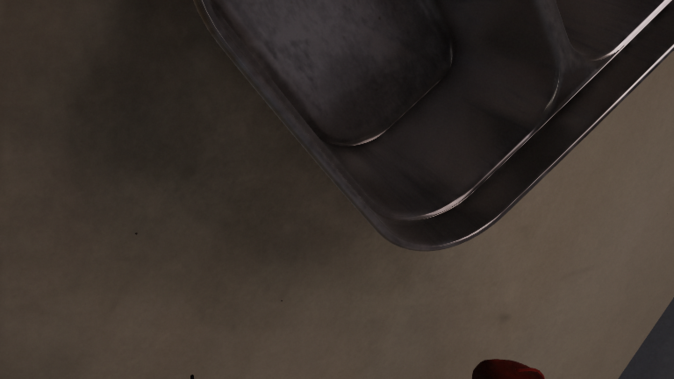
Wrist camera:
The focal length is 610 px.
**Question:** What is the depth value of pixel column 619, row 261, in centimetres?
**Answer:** Estimated at 39.6 centimetres.

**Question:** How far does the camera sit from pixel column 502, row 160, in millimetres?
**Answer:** Around 215 millimetres.

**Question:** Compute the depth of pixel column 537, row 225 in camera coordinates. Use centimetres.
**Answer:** About 33.3 centimetres.

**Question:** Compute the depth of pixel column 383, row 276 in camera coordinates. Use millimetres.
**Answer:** Close to 289 millimetres.

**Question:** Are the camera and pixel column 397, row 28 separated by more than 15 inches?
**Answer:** Nope.

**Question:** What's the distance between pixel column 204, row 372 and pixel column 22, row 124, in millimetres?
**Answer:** Looks like 130 millimetres.

